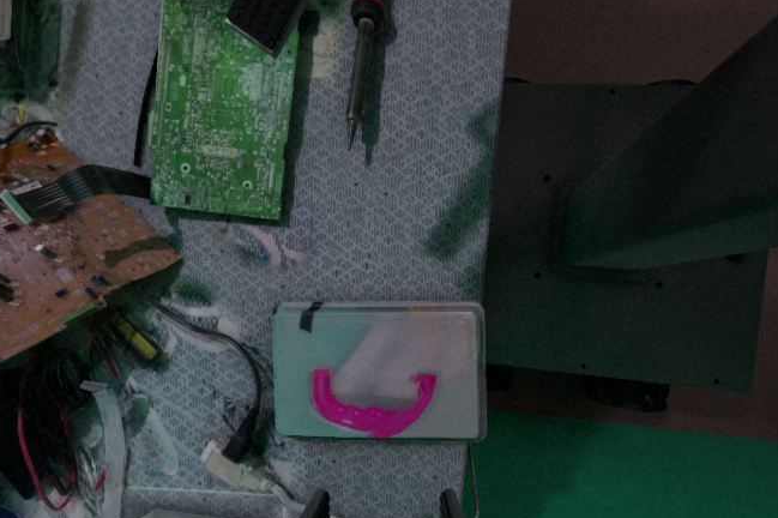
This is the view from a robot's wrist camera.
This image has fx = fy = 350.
Is the storage box lid at (325, 349) leftward or rightward of the gripper?
[1] right [2] left
2
What's the left/right, up/down, in/out move that gets the jaws onto the green circuit board at (236, 164)?
[1] 128 millimeters to the right, 228 millimeters down, 91 millimeters forward [2] 128 millimeters to the right, 228 millimeters up, 91 millimeters forward [3] 128 millimeters to the left, 228 millimeters down, 91 millimeters forward [4] 128 millimeters to the left, 228 millimeters up, 91 millimeters forward
4
What planar nudge makes the fingers point straight at the point at (193, 515)?
[1] 176 millimeters to the right, 73 millimeters up [2] 176 millimeters to the left, 73 millimeters down [3] 176 millimeters to the right, 73 millimeters down [4] 176 millimeters to the left, 73 millimeters up
2
Project the fingertip-to-storage box lid at (325, 349) vector onto the approach axis: how long is it?
[1] 83 millimeters [2] 49 millimeters
1
To get the storage box lid at (325, 349) straight ahead of the gripper, up or down in its camera view?
[1] down [2] up
2
